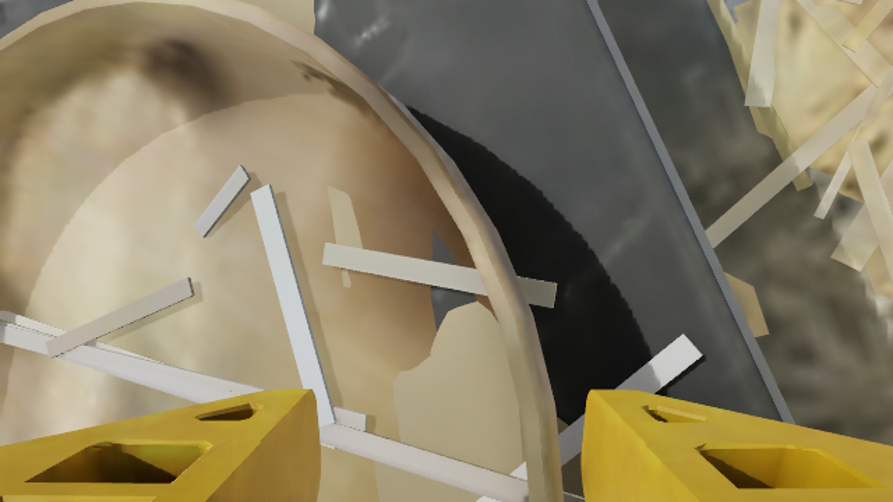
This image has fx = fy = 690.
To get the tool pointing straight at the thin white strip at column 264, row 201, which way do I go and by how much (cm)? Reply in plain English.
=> 3.5 cm to the left and 0.9 cm up in the end effector's frame.
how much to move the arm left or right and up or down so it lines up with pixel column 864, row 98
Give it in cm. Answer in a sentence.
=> Jog 9.3 cm to the right and 2.2 cm up.
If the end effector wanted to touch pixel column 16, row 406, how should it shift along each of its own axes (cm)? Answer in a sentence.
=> The TCP reaches pixel column 16, row 406 after a tool-frame translation of 10.6 cm to the left, 5.0 cm down and 6.8 cm forward.
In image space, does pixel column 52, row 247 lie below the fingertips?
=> No.
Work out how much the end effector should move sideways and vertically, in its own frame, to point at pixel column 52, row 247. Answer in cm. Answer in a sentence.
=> To center pixel column 52, row 247 on the tool axis, the gripper moves 9.5 cm to the left and 1.3 cm down.
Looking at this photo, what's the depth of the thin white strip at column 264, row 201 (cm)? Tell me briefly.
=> 13.4 cm from the camera.
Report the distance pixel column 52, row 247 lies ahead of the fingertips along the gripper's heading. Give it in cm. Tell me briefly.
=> Roughly 8.1 cm.
